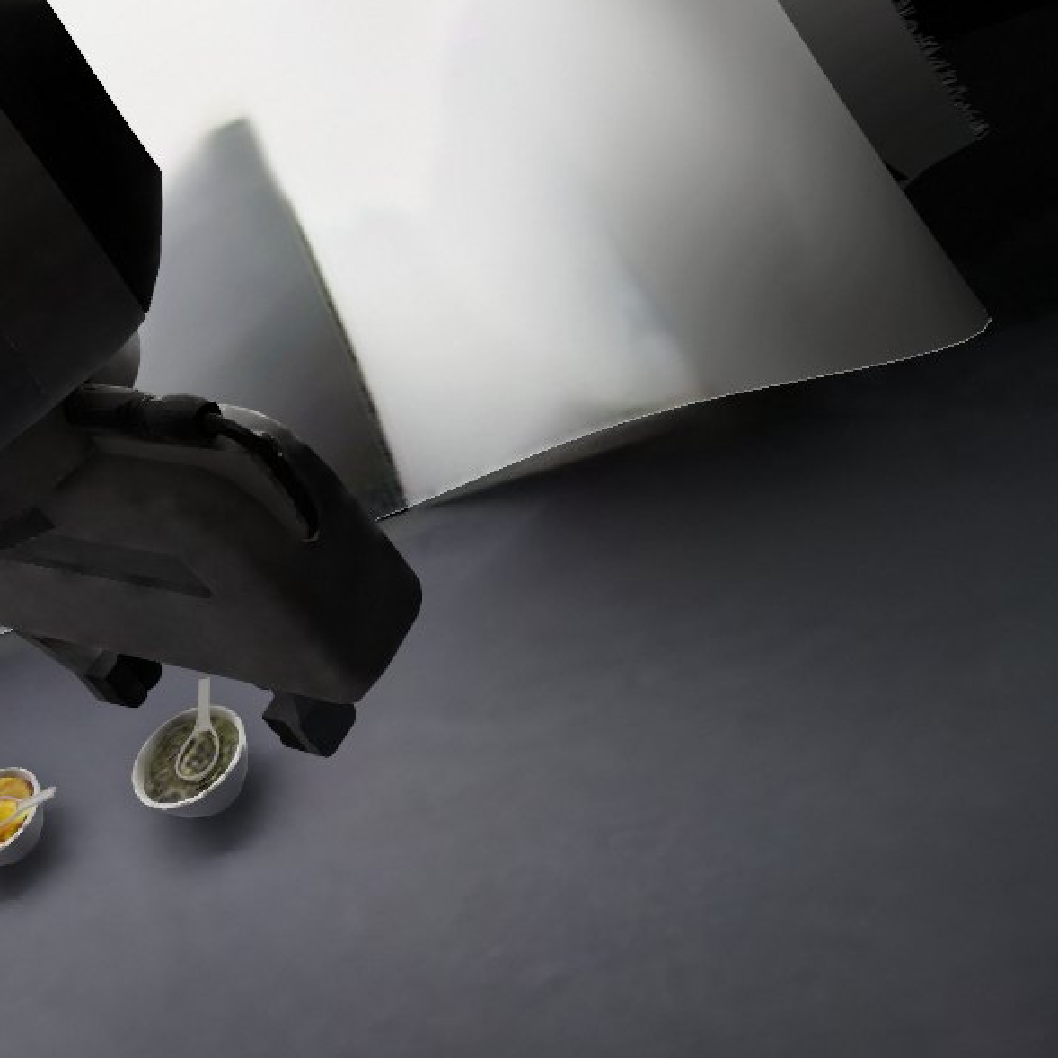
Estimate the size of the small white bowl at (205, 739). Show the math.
Actual size ≈ 4.1 cm
Opposite edges: (158, 808), (238, 716)
Apparent size = sqrt((238 - 158)^2 + (808 - 716)^2) = 122 px
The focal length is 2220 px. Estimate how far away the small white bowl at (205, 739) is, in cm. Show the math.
Depth = focal length * actual size / apparent size = 2220 * 4.1 / 122 = 74.6 cm
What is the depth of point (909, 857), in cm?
61.8
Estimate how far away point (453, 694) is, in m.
0.74
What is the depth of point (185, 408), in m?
0.51
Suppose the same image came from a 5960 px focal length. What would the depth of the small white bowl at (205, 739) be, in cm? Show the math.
Depth = focal length * actual size / apparent size = 5960 * 4.1 / 122 = 200.3 cm
